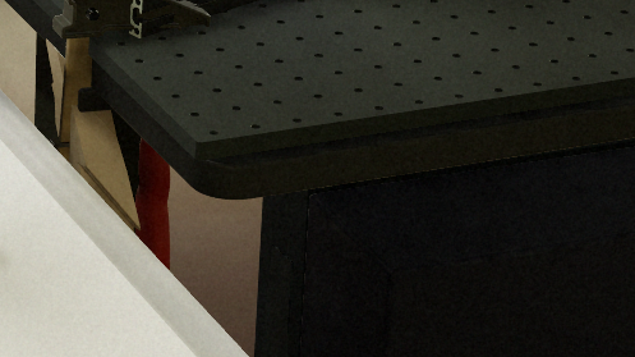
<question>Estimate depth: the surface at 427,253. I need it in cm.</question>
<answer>301 cm</answer>
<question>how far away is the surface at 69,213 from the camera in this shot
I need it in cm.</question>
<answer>245 cm</answer>
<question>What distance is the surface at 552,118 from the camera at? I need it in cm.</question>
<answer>259 cm</answer>
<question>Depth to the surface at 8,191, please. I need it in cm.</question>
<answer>247 cm</answer>
